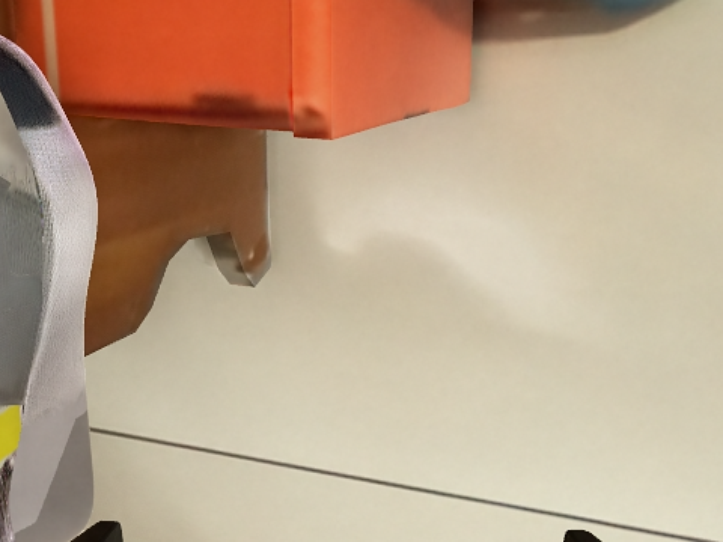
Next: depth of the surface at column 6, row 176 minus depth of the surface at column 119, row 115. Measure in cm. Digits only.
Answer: -9.4
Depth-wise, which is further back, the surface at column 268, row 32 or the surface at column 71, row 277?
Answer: surface at column 268, row 32
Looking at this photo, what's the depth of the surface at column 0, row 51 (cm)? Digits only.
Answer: 21.1
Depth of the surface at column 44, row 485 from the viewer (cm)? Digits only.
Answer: 24.7
